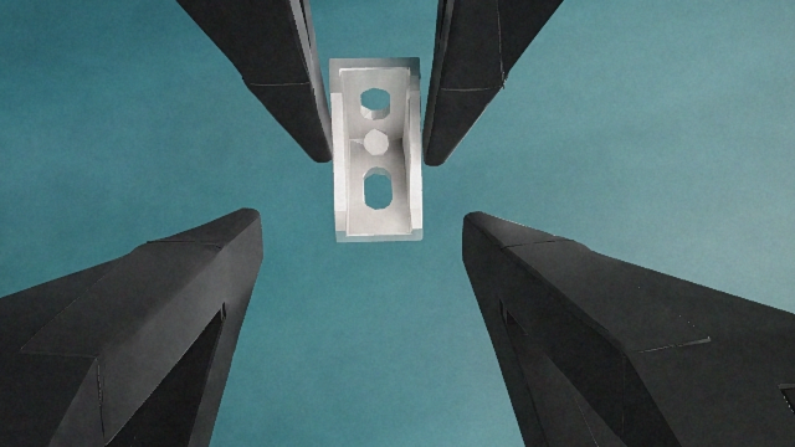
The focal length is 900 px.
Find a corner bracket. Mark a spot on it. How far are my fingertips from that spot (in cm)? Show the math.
Where the fingertips would meet: at (362, 234), depth ≈ 16.3 cm
Corner bracket: at (394, 130), depth ≈ 20.1 cm
Forward = object depth - fingertip depth = 20.1 - 16.3 = 3.8 cm
Right of the fingertips ≈ 0.6 cm
Down from the fingertips ≈ -2.3 cm
Distance = √(forward² + right² + down²) = √(3.8² + 0.6² + (-2.3)²) = 4.5 cm
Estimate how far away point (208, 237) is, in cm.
14.1
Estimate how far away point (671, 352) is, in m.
0.092
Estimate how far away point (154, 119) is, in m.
0.302
